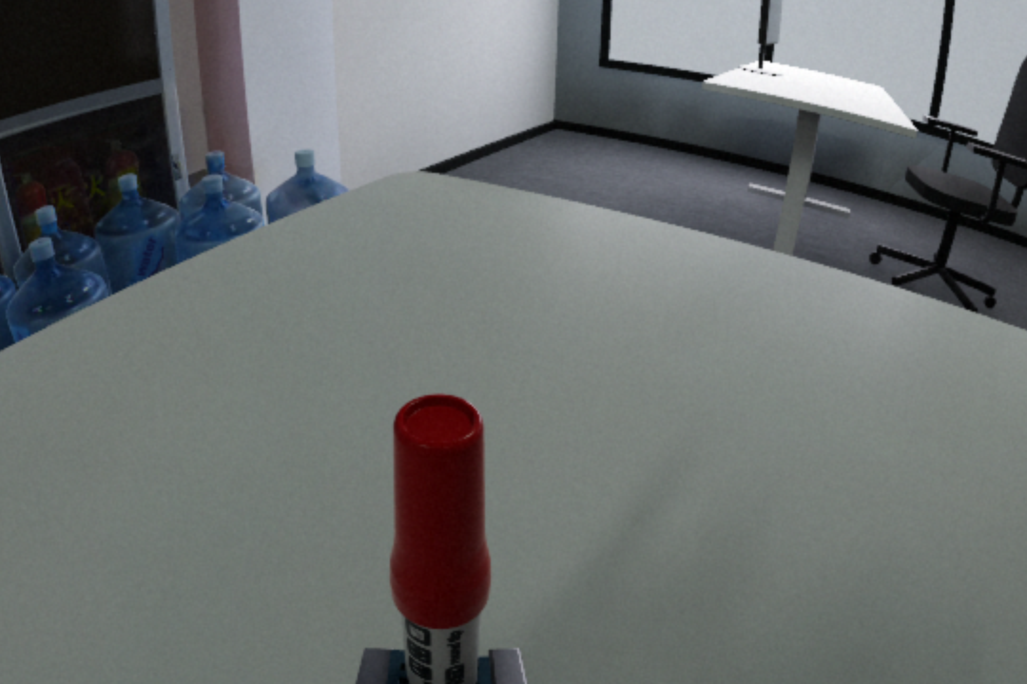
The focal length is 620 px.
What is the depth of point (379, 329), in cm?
38.3
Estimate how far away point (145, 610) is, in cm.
19.9
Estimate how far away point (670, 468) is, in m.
0.27
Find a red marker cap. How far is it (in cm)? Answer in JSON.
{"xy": [432, 475], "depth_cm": 6.5}
